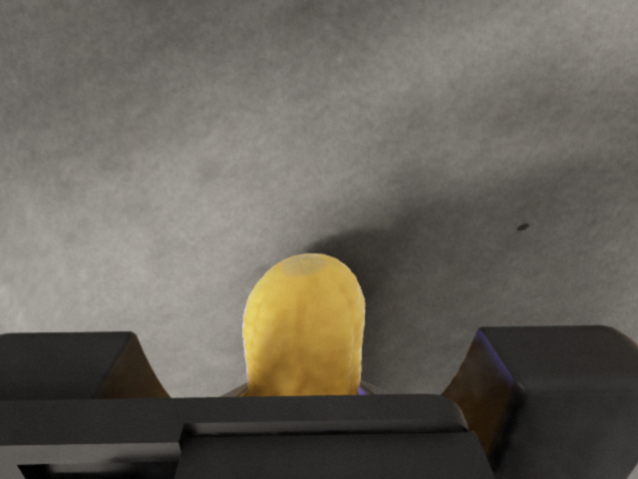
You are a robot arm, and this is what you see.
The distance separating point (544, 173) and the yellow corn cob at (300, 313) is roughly 115 mm.
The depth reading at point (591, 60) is 151 mm.
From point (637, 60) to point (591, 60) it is 17 mm.
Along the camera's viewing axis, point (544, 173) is 160 mm out.
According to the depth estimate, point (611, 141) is 158 mm from the camera.
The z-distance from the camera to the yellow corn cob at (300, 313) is 119 mm.
